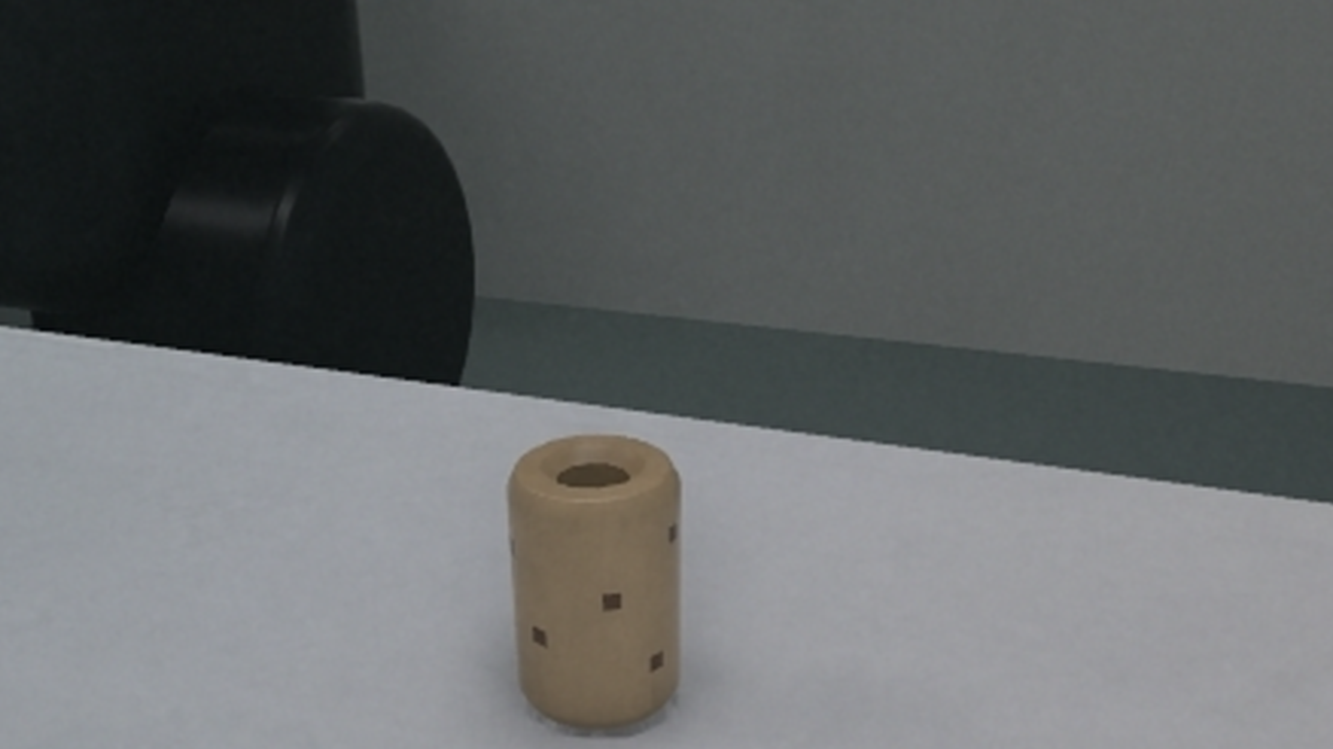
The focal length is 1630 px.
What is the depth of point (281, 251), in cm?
44.6
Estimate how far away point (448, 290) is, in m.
0.529
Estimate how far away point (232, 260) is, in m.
0.450
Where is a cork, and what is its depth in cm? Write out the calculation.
Location: (610, 564)
Endpoints: (593, 435), (593, 730)
Apparent size = 730 − 435 = 295 px
Actual size ≈ 2.9 cm
Distance from the camera = focal length × actual size / apparent size = 1630 × 2.9 / 295 = 16.0 cm
